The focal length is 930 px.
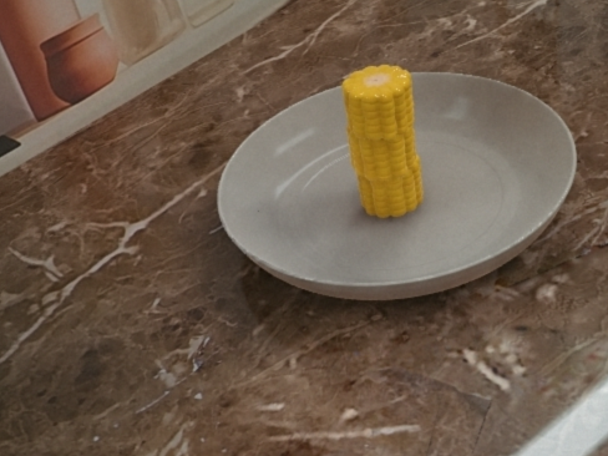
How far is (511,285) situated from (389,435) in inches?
5.35

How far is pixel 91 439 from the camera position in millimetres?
552

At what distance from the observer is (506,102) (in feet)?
2.29

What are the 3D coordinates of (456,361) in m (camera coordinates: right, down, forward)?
(0.090, 0.079, 0.545)

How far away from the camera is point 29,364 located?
61.5cm

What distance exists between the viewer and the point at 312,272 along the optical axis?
0.62 meters

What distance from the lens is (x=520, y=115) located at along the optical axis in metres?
0.69

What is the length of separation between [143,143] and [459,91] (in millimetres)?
276

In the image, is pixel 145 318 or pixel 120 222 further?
pixel 120 222

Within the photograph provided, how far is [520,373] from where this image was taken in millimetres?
530

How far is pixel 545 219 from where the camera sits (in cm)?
57.0

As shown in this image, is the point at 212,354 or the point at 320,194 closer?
the point at 212,354

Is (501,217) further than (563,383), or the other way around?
(501,217)

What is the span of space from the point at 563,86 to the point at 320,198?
0.23 meters

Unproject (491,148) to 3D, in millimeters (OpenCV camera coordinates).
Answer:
(140, -59, 692)

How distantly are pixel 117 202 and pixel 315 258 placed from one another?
0.651 feet

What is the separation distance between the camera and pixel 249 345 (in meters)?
0.59
